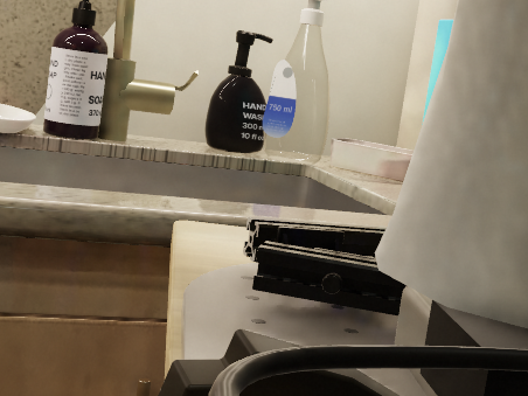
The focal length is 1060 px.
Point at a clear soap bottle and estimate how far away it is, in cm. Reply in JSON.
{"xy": [300, 126], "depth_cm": 153.1}
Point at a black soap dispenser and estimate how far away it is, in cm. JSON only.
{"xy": [223, 129], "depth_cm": 153.9}
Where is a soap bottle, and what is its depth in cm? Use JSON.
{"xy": [82, 106], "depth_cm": 142.1}
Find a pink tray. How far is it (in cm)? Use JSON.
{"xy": [373, 155], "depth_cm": 151.4}
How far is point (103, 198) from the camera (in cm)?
100.8
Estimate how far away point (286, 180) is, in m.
1.551
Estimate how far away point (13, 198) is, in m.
0.943
